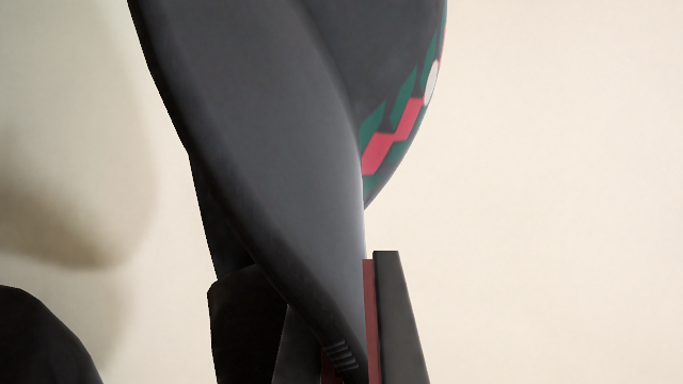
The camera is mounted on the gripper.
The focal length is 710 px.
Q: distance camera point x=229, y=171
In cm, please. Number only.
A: 8.6
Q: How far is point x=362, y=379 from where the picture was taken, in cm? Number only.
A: 9.7
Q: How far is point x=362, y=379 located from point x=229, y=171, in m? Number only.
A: 0.034
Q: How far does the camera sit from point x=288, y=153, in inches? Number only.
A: 4.1
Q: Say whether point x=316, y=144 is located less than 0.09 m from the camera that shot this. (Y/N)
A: N
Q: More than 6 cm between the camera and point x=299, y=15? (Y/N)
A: Y
